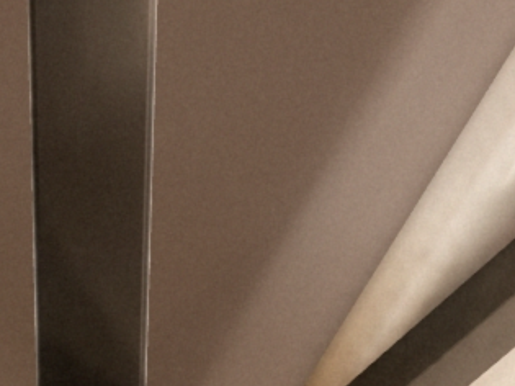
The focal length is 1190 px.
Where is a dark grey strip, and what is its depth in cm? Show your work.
Pixel: (432, 344)
Edges: (431, 311), (484, 372)
Span in pixels = sqrt((484 - 431)^2 + (372 - 311)^2) = 81 px
Real span: about 1.8 cm
Distance from the camera = focal length * real span / span in pixels = 1190 * 1.8 / 81 = 26.4 cm
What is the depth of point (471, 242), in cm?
26.3
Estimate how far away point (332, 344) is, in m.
0.295
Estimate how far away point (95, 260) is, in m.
0.126
